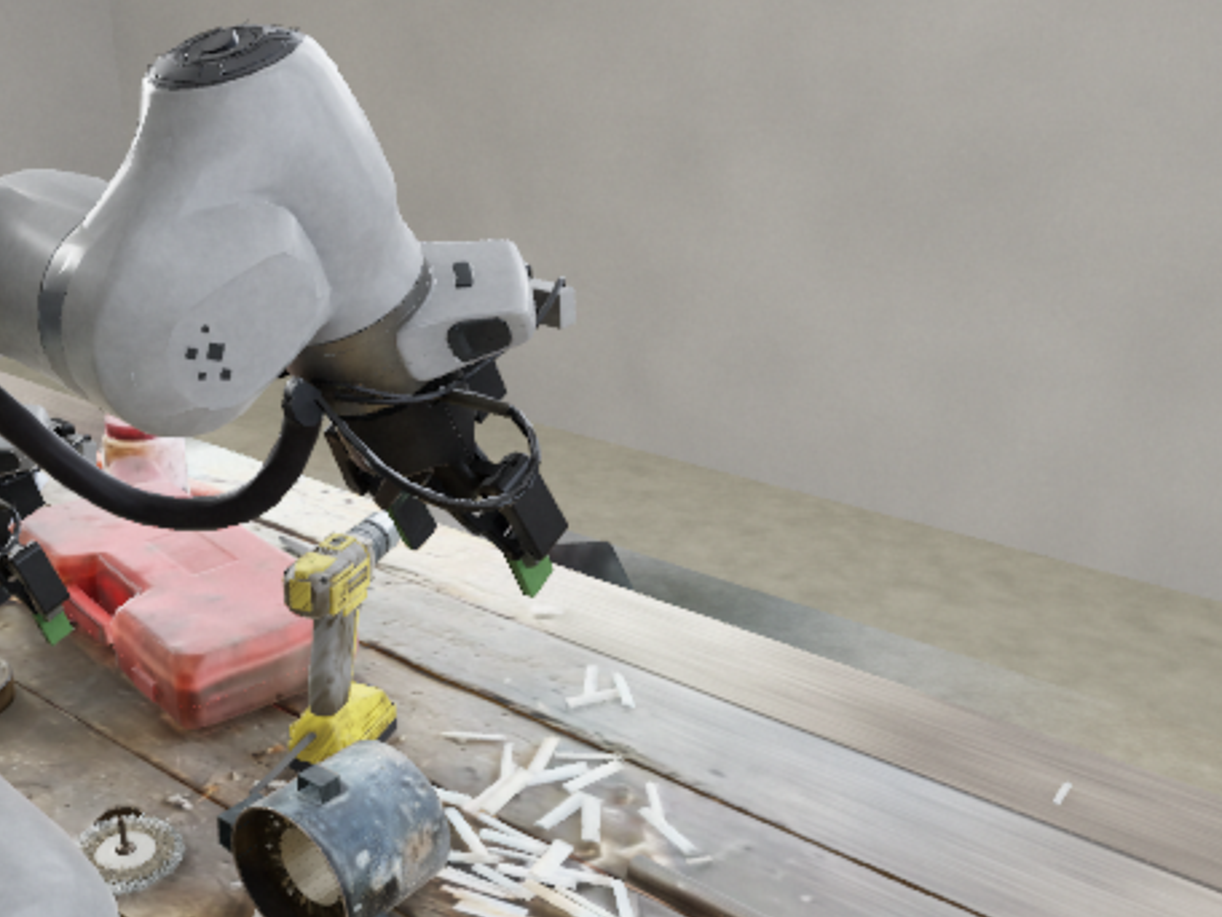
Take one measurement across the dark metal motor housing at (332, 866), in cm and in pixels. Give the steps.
Actual size: about 18.1 cm
Edge pixels: (254, 908), (444, 809)
Size in pixels = sqrt((444 - 254)^2 + (908 - 809)^2) = 214 px
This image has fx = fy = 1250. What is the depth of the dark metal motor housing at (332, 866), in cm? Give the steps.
Depth = focal length * actual size / size in pixels = 1250 * 18.1 / 214 = 105.7 cm
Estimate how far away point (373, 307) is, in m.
0.584
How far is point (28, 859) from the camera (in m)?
0.528
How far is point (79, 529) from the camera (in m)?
1.542
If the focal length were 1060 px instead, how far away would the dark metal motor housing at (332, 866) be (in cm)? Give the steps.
Depth = focal length * actual size / size in pixels = 1060 * 18.1 / 214 = 89.7 cm
